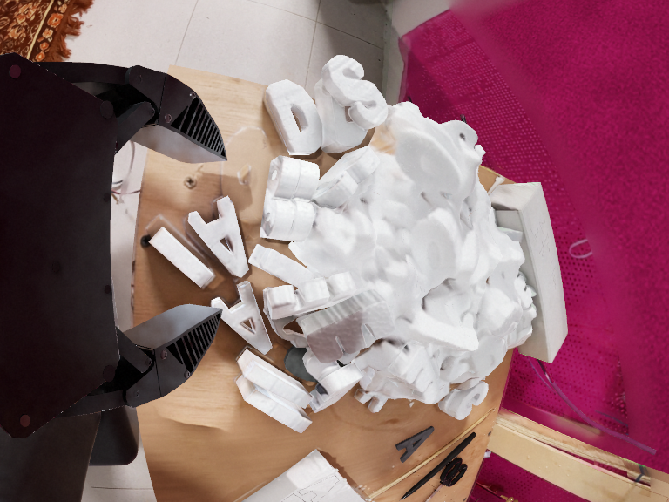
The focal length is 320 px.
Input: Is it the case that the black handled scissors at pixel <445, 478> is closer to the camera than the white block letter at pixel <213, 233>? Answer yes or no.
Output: No.
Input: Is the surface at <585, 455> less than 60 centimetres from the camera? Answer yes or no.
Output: Yes.
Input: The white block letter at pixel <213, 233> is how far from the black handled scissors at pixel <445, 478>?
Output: ~474 millimetres.
